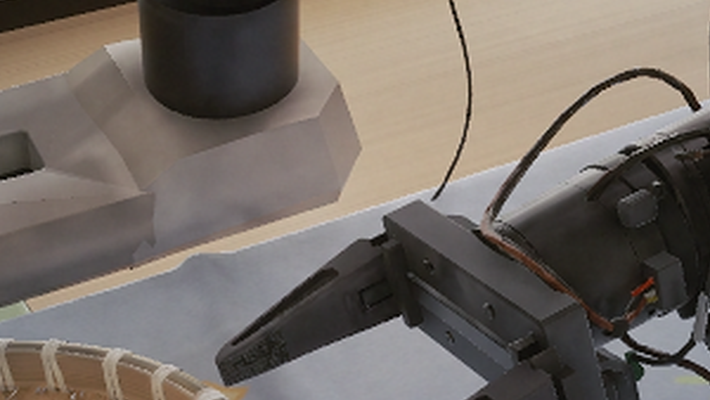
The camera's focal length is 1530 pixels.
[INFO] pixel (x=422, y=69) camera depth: 2455 mm
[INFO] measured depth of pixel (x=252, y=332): 541 mm
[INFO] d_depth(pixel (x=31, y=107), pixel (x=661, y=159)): 316 mm
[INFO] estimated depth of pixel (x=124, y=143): 806 mm
